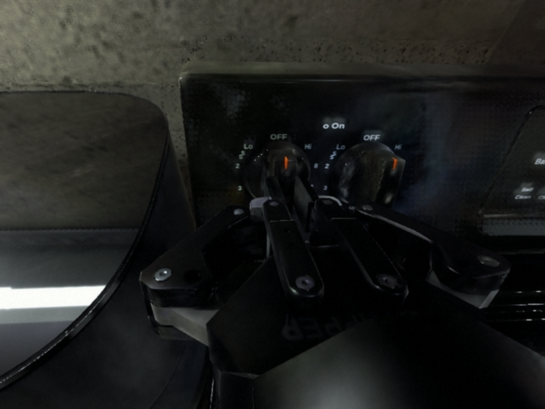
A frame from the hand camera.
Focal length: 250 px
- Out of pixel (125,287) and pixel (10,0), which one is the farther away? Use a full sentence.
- Looking at pixel (125,287) and pixel (10,0), the one further back is pixel (10,0).
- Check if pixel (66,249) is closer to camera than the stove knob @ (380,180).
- yes
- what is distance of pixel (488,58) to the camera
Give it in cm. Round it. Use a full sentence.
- The estimated depth of pixel (488,58) from the camera is 28 cm.
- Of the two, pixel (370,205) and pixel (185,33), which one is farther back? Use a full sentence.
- When pixel (370,205) and pixel (185,33) are compared by camera distance, the farther is pixel (185,33).
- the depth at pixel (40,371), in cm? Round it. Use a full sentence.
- The camera depth at pixel (40,371) is 9 cm.
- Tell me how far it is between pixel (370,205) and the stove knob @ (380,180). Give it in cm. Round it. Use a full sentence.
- The real-world distance between pixel (370,205) and the stove knob @ (380,180) is approximately 6 cm.
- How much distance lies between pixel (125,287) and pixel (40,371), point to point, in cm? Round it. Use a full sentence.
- The segment joining pixel (125,287) and pixel (40,371) has a length of 4 cm.
